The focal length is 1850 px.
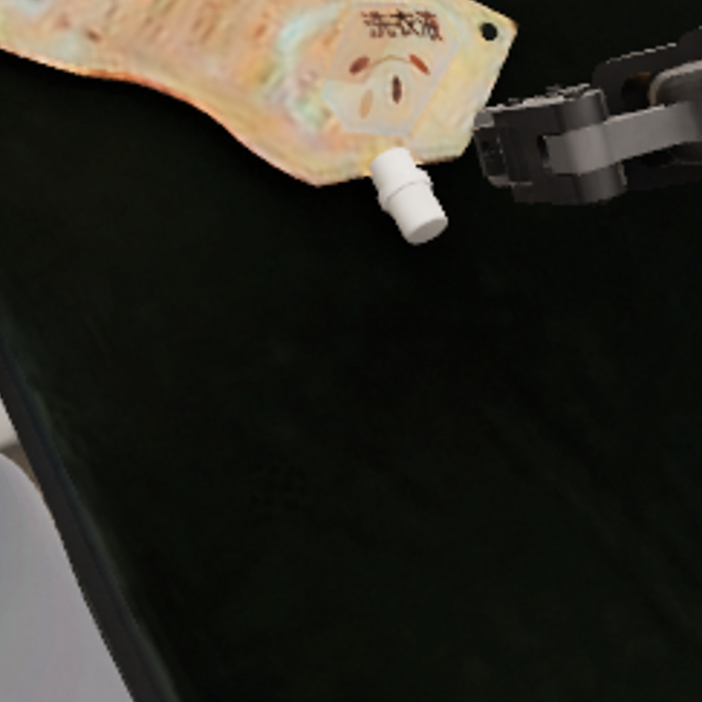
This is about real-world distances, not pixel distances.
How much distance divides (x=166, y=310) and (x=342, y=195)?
3.10 inches

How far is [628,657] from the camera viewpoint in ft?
1.821

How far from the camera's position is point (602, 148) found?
0.417 m

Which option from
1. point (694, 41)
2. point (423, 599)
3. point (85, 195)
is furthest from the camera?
point (85, 195)

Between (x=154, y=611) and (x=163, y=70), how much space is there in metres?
0.184

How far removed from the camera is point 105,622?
1.769 ft

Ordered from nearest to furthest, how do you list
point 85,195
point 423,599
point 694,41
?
1. point 694,41
2. point 423,599
3. point 85,195

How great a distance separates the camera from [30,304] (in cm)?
56.4

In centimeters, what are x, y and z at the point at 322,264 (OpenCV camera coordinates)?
(-0.9, -2.8, 60.0)

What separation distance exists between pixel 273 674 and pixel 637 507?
0.437 ft

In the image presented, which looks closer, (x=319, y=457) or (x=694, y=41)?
(x=694, y=41)

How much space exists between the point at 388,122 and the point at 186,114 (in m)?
0.067

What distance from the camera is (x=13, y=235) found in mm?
575

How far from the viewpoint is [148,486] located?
1.780 feet

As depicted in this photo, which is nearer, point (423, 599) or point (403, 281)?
point (423, 599)

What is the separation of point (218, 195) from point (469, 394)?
104mm

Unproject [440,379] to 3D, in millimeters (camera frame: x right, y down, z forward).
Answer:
(28, 9, 589)

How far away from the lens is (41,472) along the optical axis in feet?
1.822

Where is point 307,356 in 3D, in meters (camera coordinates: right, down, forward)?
(-0.013, 0.002, 0.580)

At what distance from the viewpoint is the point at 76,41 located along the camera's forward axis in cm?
60.4

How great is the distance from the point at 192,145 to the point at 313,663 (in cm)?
18.1

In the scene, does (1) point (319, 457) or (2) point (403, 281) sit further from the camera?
(2) point (403, 281)

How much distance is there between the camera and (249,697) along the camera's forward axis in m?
0.518
